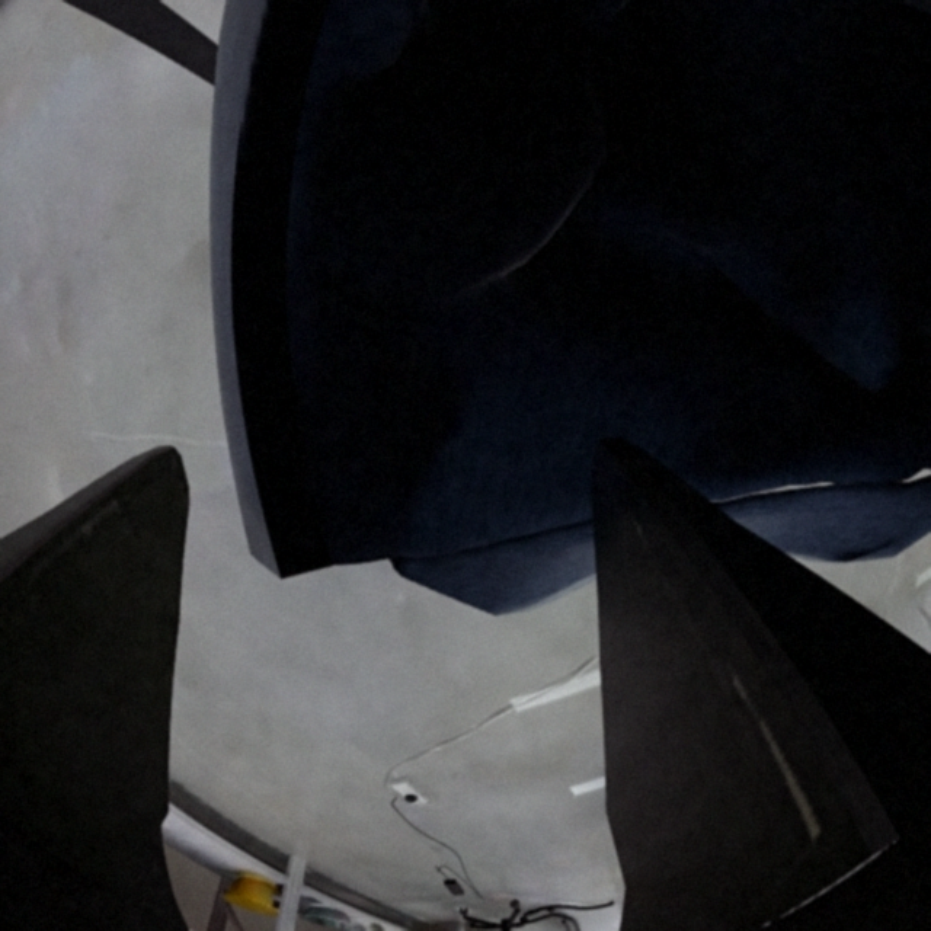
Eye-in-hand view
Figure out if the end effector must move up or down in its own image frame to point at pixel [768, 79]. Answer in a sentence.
Go up to aim at pixel [768, 79].
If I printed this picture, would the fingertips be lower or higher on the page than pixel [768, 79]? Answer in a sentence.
In the picture, the fingertips appear lower than pixel [768, 79].
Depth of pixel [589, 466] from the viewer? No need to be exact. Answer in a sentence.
It's roughly 0.12 metres from the lens.
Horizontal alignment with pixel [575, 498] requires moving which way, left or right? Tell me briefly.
Right, that's it.
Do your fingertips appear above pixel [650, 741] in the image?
Yes.
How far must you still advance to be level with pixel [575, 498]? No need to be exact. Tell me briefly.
About 0.04 metres along the axis.
